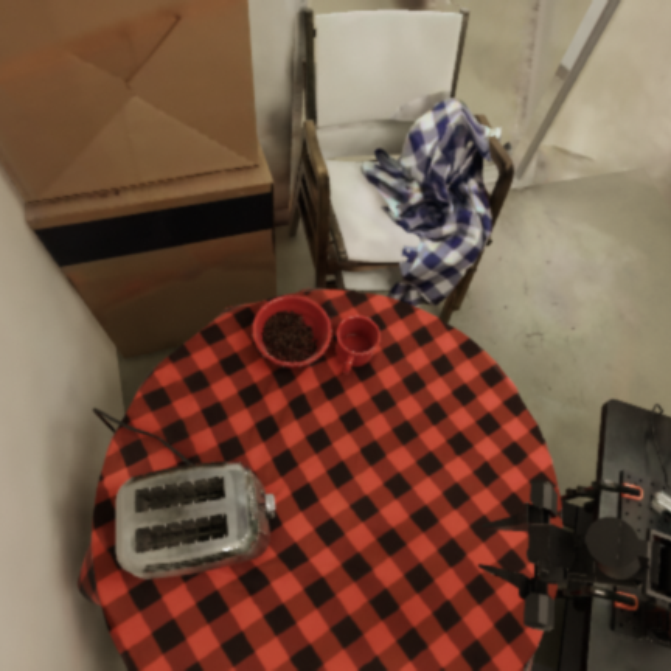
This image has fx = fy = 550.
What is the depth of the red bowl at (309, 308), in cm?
114.2
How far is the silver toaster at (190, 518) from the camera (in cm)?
81.8
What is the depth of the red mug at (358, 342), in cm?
116.5
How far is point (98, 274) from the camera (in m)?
1.46
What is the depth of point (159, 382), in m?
1.12
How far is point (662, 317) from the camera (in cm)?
230.7
